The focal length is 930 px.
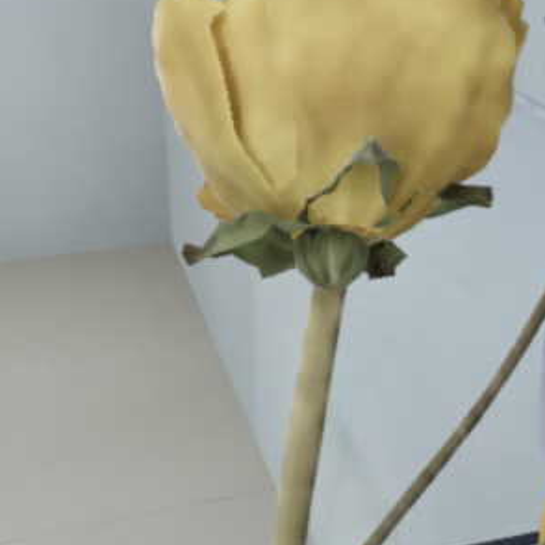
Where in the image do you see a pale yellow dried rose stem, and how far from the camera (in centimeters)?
[310,154], 8.1 centimeters

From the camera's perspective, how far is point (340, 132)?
3.16 inches

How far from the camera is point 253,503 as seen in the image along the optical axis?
1754mm

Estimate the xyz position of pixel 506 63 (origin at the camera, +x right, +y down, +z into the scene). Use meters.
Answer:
(0.022, -0.019, 0.084)

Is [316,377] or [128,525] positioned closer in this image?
[316,377]

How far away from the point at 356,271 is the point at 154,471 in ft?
5.961

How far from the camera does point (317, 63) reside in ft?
0.259

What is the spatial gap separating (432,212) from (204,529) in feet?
5.499

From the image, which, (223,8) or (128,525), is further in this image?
(128,525)

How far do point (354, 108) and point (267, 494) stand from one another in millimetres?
1751

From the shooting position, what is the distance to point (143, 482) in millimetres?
1816

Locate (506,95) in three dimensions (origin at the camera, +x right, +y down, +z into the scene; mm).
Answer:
(23, -17, 90)

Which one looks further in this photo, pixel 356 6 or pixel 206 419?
pixel 206 419

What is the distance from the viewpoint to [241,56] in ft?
0.268

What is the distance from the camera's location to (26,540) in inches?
66.30

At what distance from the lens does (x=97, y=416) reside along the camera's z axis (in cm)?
201.9

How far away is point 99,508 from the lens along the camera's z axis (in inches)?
69.02

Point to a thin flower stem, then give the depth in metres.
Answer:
(525, 336), 0.154 metres
